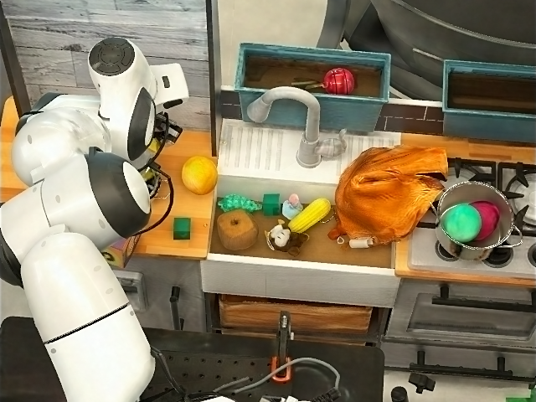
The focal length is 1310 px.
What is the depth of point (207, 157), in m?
2.342
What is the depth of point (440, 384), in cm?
275.5
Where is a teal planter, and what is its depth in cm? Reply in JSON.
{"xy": [501, 113], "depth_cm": 220.0}
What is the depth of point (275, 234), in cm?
233.7
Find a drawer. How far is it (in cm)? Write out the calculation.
Location: (405, 358)
Edges: (457, 374), (459, 348)
Apparent size = sqrt((459 - 457)**2 + (374 - 348)**2) = 26 px
Actual size ~ 5.1 cm
Distance from the camera = focal length * actual size / apparent size = 1310 * 5.1 / 26 = 257.0 cm
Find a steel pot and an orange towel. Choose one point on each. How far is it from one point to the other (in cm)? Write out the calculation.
Steel pot: pixel (450, 201), depth ~ 225.0 cm
Orange towel: pixel (384, 216), depth ~ 222.7 cm
Gap across the image ~ 11.7 cm
Depth gap = 225.0 - 222.7 = 2.3 cm
Straight-line distance = sqrt(gap across the image**2 + depth gap**2) = sqrt(11.7**2 + 2.3**2) = 11.9 cm
